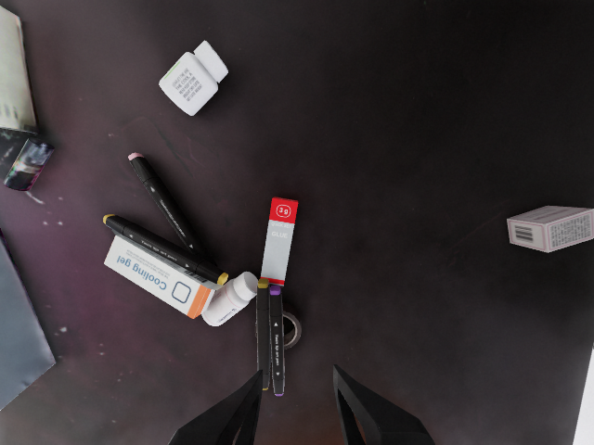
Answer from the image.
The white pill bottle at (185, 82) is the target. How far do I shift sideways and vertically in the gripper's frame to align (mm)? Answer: Left by 97 mm, up by 237 mm.
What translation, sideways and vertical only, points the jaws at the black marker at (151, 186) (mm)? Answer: Left by 152 mm, up by 155 mm.
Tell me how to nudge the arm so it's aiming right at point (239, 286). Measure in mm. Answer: Left by 62 mm, up by 51 mm.
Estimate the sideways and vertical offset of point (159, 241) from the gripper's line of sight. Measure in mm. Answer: Left by 147 mm, up by 98 mm.
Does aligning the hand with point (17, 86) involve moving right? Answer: No.
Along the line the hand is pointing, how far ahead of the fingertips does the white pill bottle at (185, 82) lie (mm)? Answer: About 8 mm.
